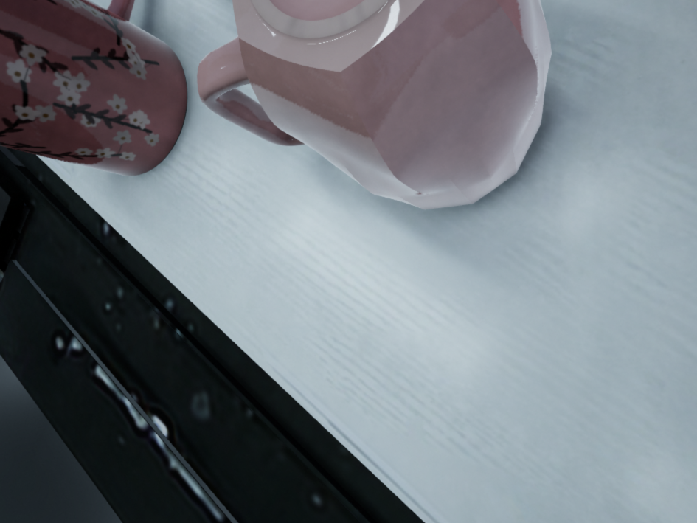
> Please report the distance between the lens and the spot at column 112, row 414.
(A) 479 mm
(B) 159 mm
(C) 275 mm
(C) 275 mm
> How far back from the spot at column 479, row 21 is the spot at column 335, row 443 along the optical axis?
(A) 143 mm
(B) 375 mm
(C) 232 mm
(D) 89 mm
(A) 143 mm
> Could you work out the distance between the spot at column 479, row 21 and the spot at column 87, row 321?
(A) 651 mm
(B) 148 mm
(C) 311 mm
(C) 311 mm
